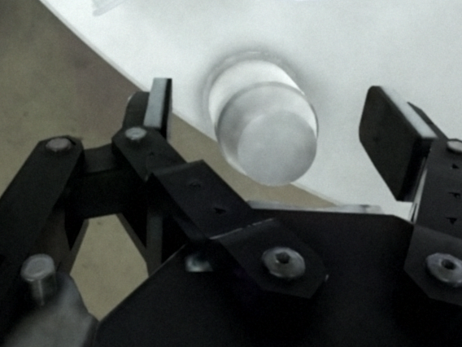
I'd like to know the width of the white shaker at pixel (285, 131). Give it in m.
~0.037 m
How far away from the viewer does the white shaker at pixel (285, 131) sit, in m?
~0.160 m
